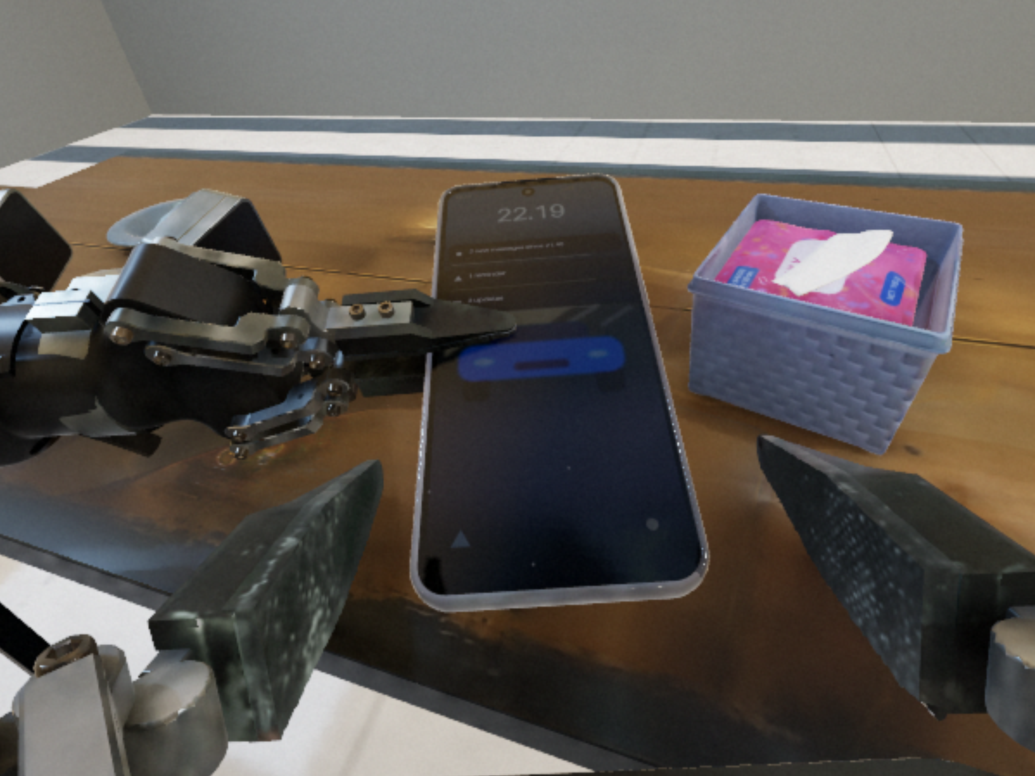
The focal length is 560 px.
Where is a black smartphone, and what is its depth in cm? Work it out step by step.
Pixel: (553, 420)
Edges: (423, 399), (668, 384)
Apparent span = sqrt((668 - 423)**2 + (399 - 384)**2) = 245 px
True span ~ 8.0 cm
Distance from the camera = focal length * true span / apparent span = 560 * 8.0 / 245 = 18.3 cm
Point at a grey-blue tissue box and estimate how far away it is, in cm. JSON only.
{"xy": [871, 396], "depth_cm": 29.5}
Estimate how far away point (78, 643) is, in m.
0.061
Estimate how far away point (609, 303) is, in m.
0.203
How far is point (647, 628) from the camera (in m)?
0.247
